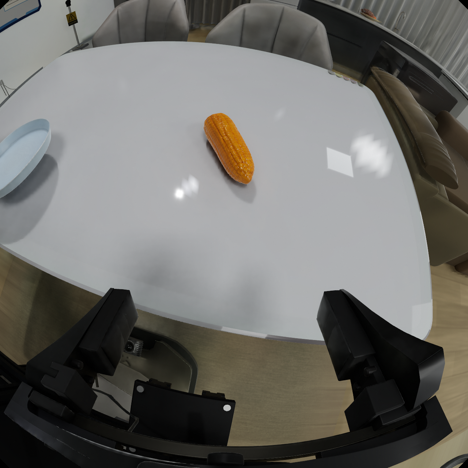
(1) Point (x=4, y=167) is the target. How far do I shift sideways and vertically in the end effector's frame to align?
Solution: 15.7 in left, then 3.8 in up.
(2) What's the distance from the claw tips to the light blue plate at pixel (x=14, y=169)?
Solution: 15.7 in.
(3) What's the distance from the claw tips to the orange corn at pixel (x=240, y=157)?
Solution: 8.4 in.
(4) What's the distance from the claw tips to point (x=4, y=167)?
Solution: 17.5 in.
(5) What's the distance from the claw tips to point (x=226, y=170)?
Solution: 8.6 in.
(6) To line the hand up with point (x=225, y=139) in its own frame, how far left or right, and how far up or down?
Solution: 0.3 in left, then 3.3 in up.
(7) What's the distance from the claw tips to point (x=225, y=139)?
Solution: 9.4 in.
